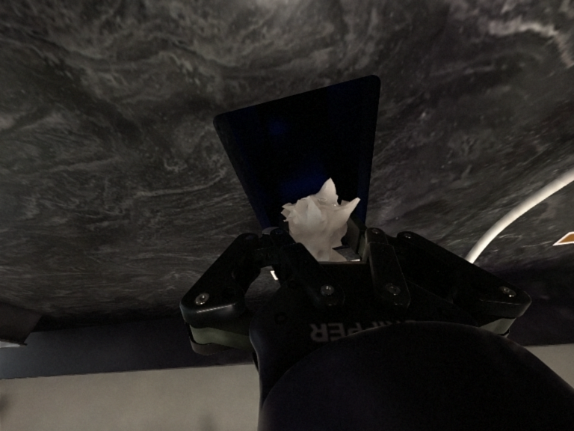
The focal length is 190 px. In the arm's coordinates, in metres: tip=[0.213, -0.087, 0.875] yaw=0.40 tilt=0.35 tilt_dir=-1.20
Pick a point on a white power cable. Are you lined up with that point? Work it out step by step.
White power cable: at (554, 183)
Where the gripper would land: (289, 75)
Gap right in the image ≈ 0.221 m
Gap up in the image ≈ 0.026 m, ignoring height (the point only appears below the landing spot because of the viewpoint)
Image right, in the arm's axes = (cos(yaw), sin(yaw)) = (cos(0.40), sin(0.40)) = (0.921, 0.389)
Image up, in the arm's axes = (-sin(yaw), cos(yaw)) = (-0.389, 0.921)
Move = gap right * image right + gap up * image up = 0.221 * (0.921, 0.389) + 0.026 * (-0.389, 0.921) = (0.193, 0.110) m
Target = tip + move = (0.213, -0.087) + (0.193, 0.110) = (0.406, 0.023) m
Distance to move = sqrt(0.193^2 + 0.110^2) = 0.222 m
Lined up (within 0.02 m)? 0.222 >= 0.02, so no
